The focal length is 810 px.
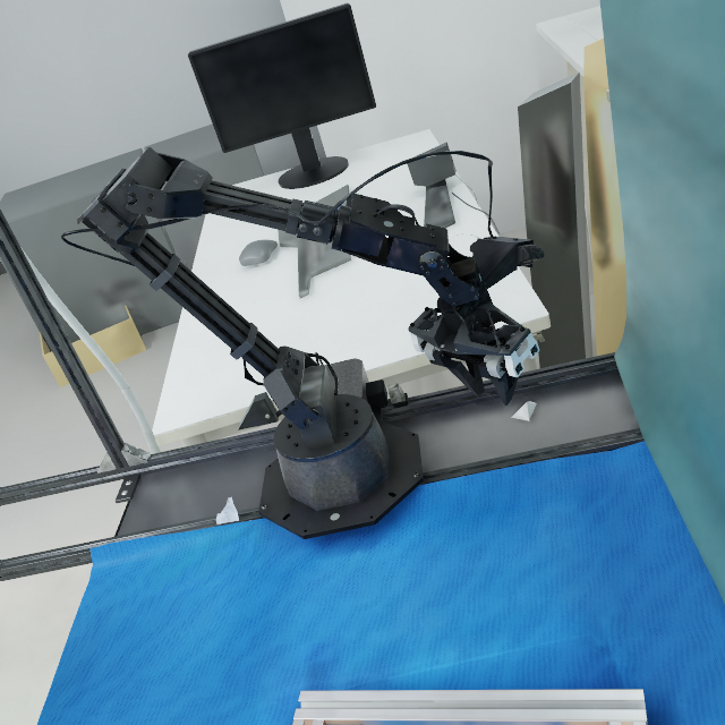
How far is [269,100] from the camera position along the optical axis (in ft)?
6.787

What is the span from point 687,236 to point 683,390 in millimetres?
189

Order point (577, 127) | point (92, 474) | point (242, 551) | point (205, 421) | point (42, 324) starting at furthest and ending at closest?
point (577, 127) → point (205, 421) → point (92, 474) → point (42, 324) → point (242, 551)

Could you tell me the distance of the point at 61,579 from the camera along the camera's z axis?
2.190 m

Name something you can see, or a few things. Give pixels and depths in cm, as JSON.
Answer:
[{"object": "mouse", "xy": [255, 249], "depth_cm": 175.4}]

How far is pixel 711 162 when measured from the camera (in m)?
0.603

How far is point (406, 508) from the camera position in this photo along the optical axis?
95.2cm

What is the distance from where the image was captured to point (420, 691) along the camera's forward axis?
2.330 ft

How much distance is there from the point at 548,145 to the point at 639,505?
41.50 inches

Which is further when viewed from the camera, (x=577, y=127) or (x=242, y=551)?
(x=577, y=127)

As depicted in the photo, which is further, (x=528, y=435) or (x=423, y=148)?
(x=423, y=148)

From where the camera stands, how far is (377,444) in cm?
95.4

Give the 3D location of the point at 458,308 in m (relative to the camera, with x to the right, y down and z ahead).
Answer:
(0.103, -0.058, 0.869)

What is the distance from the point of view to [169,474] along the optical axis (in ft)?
3.787

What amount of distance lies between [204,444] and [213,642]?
351mm

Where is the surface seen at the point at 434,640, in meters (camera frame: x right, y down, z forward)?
(0.070, 0.271, 0.789)

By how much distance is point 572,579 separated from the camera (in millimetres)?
807

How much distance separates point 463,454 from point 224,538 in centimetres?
31.3
